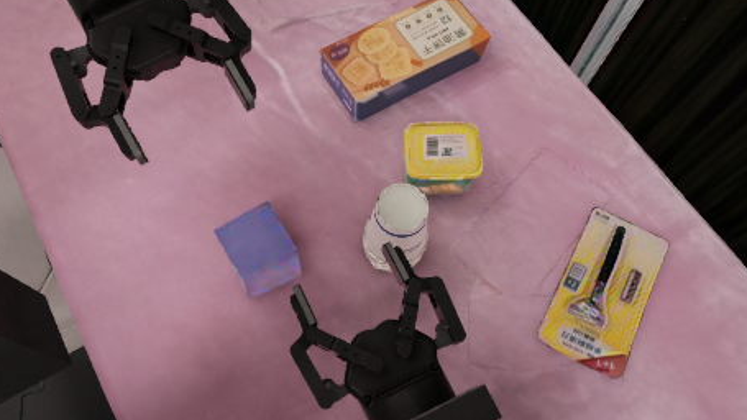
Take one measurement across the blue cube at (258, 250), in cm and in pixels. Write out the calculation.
True span: about 6.8 cm
Edges: (232, 265), (288, 235)
Apparent span = sqrt((288 - 232)^2 + (265 - 235)^2) = 64 px
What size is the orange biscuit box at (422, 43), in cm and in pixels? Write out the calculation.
True span: about 20.5 cm
Edges: (333, 88), (474, 18)
Apparent span = sqrt((474 - 333)^2 + (88 - 18)^2) = 157 px
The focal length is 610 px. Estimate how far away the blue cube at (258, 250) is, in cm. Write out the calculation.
Depth = focal length * true span / apparent span = 610 * 6.8 / 64 = 64.8 cm
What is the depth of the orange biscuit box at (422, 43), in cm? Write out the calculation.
Depth = focal length * true span / apparent span = 610 * 20.5 / 157 = 79.6 cm
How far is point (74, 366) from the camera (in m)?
1.237
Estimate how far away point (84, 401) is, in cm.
121.1
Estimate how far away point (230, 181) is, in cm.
77.0
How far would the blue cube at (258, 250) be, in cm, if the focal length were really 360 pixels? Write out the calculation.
Depth = focal length * true span / apparent span = 360 * 6.8 / 64 = 38.2 cm
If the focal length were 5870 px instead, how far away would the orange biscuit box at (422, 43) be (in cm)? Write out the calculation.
Depth = focal length * true span / apparent span = 5870 * 20.5 / 157 = 766.5 cm
